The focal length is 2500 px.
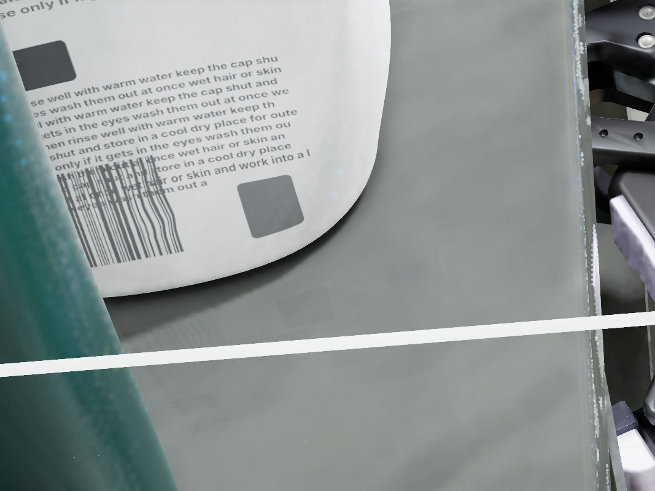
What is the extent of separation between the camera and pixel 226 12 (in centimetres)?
42.3

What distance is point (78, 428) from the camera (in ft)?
1.094

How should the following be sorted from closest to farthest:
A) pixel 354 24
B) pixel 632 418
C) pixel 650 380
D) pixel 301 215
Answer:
1. pixel 354 24
2. pixel 301 215
3. pixel 632 418
4. pixel 650 380

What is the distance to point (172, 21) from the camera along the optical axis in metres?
0.424

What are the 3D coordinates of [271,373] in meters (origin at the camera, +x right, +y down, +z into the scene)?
(-0.010, 0.023, 0.455)

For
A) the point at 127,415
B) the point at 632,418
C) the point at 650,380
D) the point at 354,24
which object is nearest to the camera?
the point at 127,415

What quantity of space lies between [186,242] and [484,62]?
7.2cm

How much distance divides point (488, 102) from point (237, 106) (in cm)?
6.4

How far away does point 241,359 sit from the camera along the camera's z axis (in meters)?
0.458

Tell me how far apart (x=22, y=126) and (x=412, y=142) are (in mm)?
186

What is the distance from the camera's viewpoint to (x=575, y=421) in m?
0.438

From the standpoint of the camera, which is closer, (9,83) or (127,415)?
(9,83)

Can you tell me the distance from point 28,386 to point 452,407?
140 mm

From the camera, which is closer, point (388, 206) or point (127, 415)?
point (127, 415)

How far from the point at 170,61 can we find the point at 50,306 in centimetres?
12.2

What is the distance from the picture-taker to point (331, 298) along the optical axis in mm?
462

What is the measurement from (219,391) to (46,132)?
5.7cm

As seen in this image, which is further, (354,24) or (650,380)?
(650,380)

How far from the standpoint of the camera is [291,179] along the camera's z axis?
449 mm

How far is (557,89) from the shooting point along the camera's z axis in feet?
1.571

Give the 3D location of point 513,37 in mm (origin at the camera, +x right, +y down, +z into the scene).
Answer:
(36, -41, 488)

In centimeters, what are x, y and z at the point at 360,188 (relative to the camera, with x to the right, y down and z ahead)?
(0.6, -1.1, 46.7)

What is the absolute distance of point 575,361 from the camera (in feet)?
1.459
